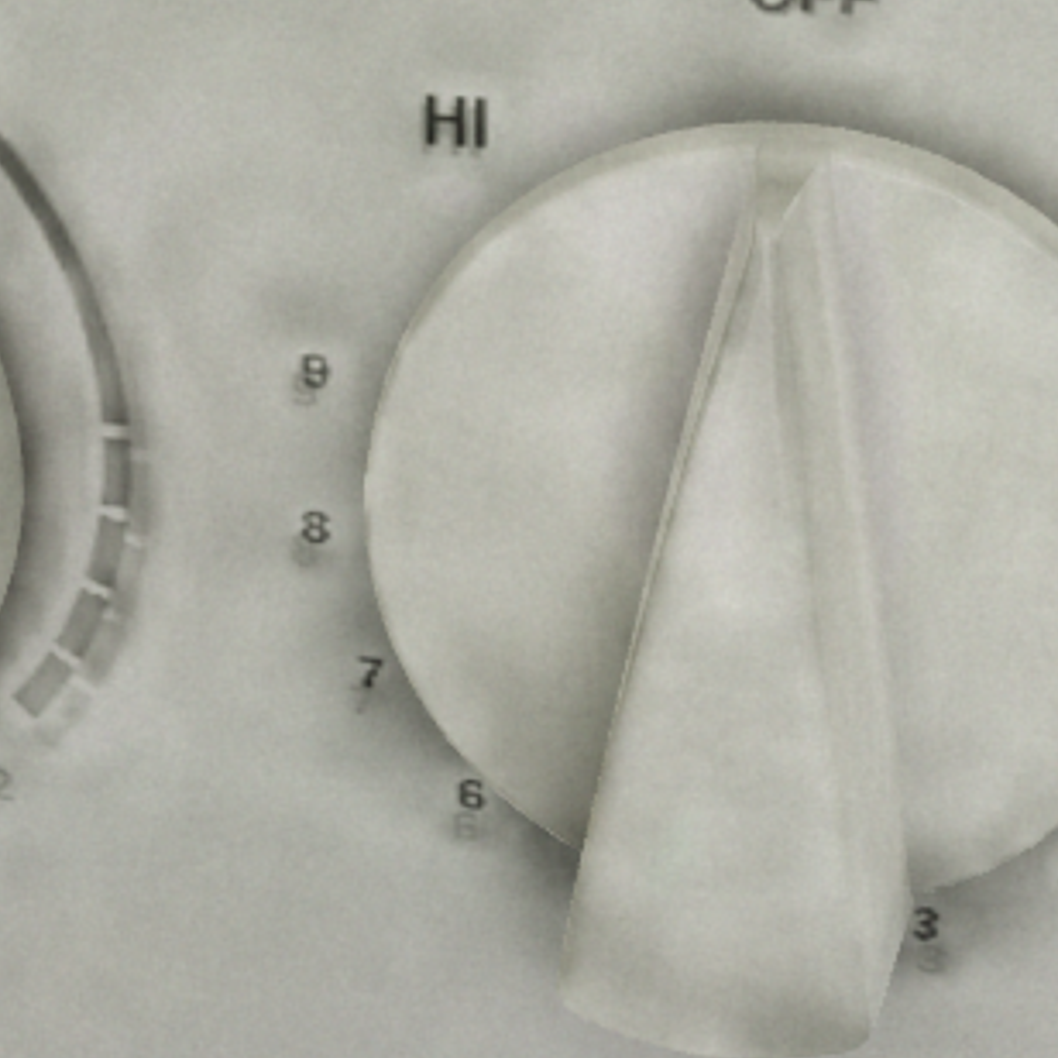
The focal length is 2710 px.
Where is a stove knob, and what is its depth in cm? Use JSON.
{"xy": [829, 661], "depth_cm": 14.2}
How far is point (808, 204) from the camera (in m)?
0.145
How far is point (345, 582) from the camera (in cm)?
17.3
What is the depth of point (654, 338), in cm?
15.5
